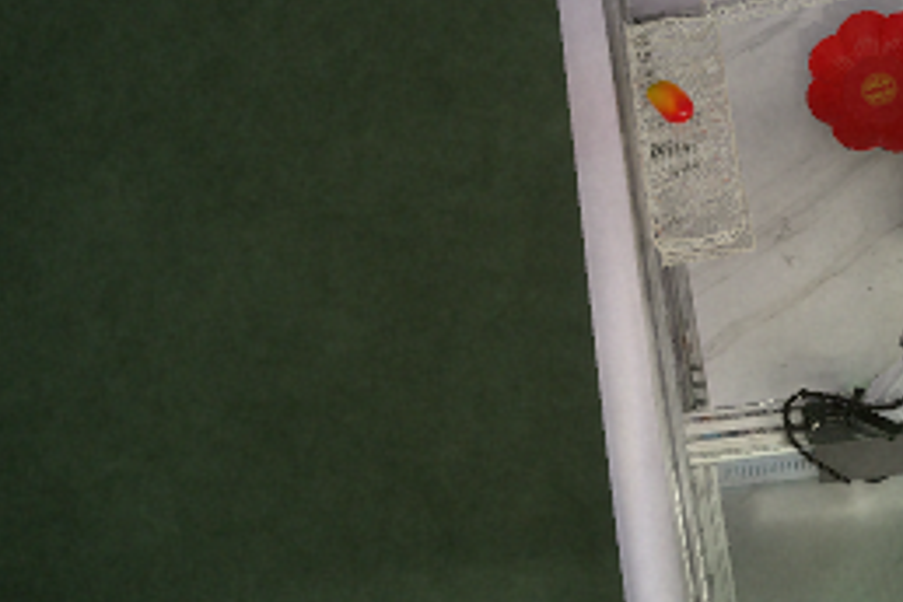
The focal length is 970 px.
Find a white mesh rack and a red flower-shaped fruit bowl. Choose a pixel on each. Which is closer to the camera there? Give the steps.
White mesh rack: pixel (722, 110), depth ~ 141.4 cm
Red flower-shaped fruit bowl: pixel (897, 78), depth ~ 167.4 cm
Comparison: 141.4 < 167.4
Closer to the camera: white mesh rack
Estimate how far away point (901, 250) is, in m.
1.646
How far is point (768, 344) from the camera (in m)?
1.676
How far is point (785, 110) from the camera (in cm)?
171.2
